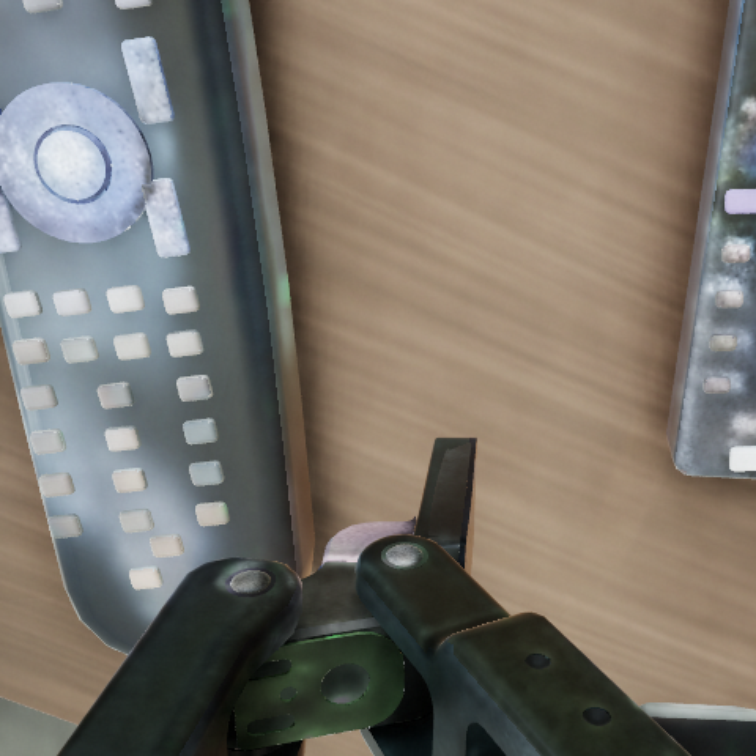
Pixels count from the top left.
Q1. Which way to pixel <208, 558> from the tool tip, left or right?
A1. Pretty sure it's left.

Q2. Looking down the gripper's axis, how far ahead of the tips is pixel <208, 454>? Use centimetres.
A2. 1.9 cm in the pointing direction.

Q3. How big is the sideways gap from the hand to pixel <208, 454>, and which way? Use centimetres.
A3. That's 9.0 cm to the left.

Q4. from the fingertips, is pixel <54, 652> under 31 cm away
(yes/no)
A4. yes

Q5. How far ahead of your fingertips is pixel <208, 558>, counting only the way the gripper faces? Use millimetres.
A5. 19 mm.

